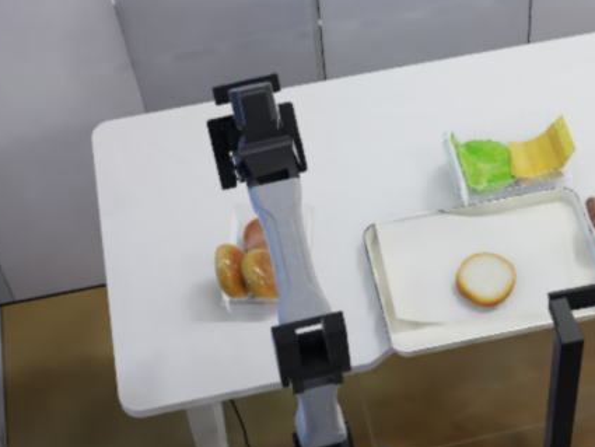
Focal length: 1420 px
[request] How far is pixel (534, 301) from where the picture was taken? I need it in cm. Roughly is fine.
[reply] ~225 centimetres
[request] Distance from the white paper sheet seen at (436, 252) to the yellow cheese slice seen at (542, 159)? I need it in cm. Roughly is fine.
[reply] ~25 centimetres
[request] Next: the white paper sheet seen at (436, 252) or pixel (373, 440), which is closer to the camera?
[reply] the white paper sheet seen at (436, 252)
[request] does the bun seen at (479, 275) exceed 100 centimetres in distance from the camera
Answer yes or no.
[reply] yes
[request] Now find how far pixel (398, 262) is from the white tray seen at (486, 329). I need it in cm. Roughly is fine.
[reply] ~18 centimetres
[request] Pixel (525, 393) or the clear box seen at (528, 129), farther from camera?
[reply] pixel (525, 393)
